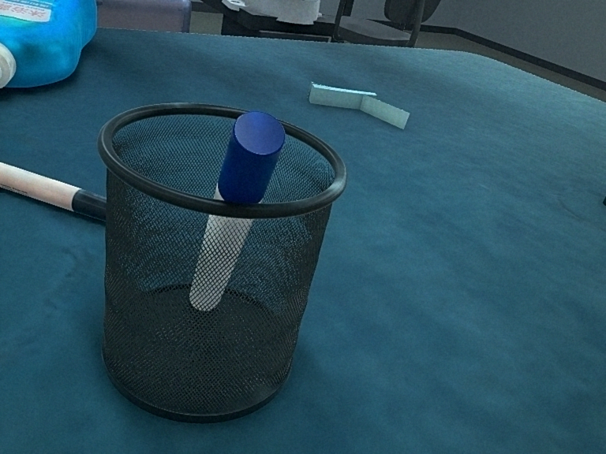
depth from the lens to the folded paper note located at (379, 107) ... 60.1 centimetres
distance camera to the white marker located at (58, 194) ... 31.3 centimetres
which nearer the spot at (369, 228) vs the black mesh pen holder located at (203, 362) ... The black mesh pen holder located at (203, 362)
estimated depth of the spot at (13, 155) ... 36.4 centimetres
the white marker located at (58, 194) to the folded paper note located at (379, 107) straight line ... 38.4 centimetres
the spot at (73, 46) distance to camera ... 48.3 centimetres
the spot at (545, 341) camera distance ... 30.8 centimetres
